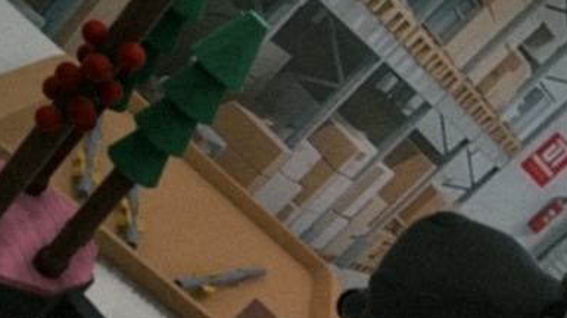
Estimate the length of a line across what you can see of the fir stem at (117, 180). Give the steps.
True size ≈ 13.4 cm
Endpoints: (39, 270), (260, 18)
Size in pixels = √((260 - 39)² + (270 - 18)²) = 335 px
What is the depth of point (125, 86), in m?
0.276
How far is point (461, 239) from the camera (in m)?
0.349
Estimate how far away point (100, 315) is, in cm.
28.9
